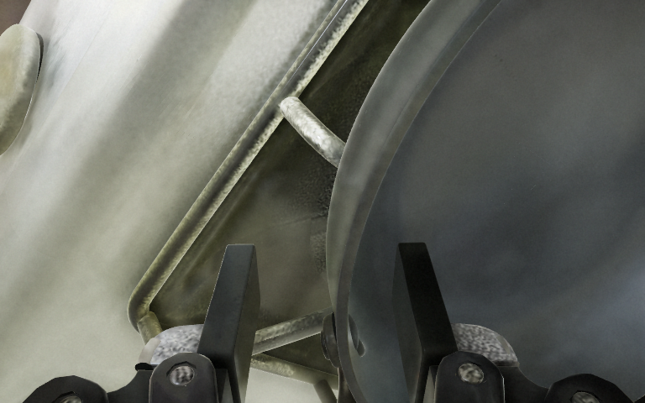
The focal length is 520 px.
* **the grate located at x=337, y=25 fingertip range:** 0.081 m.
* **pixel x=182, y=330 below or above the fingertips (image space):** Below.
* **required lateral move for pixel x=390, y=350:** Right.
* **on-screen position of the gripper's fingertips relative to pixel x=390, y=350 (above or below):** Above.
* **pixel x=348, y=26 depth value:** 0.171 m.
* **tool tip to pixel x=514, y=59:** 0.087 m.
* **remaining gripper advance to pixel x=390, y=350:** 0.023 m.
